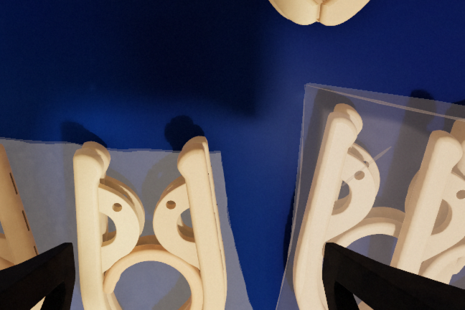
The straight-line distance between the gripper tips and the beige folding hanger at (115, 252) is 0.076 m.
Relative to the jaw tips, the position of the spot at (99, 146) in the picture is higher.
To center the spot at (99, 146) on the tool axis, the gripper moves 0.043 m to the left and 0.015 m up.
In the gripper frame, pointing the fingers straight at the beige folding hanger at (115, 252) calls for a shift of 0.037 m to the left and 0.034 m down.
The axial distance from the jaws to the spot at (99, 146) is 0.067 m.
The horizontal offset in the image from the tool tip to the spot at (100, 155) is 0.042 m to the left.
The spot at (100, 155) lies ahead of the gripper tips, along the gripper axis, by 0.062 m.
